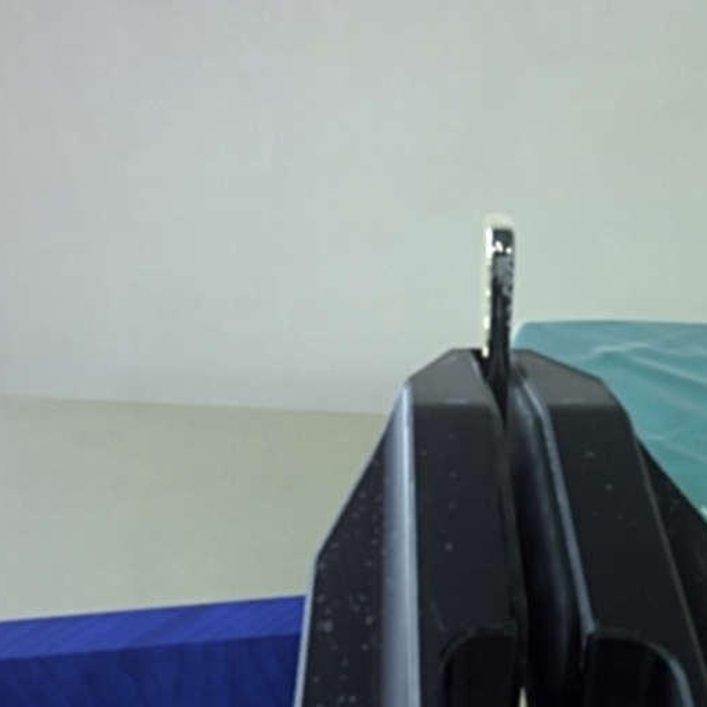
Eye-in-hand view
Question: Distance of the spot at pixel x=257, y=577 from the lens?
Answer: 50.3 centimetres.

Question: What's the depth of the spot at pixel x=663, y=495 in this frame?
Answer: 7.8 centimetres.

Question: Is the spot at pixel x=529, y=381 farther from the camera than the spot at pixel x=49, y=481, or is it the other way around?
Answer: The spot at pixel x=49, y=481.

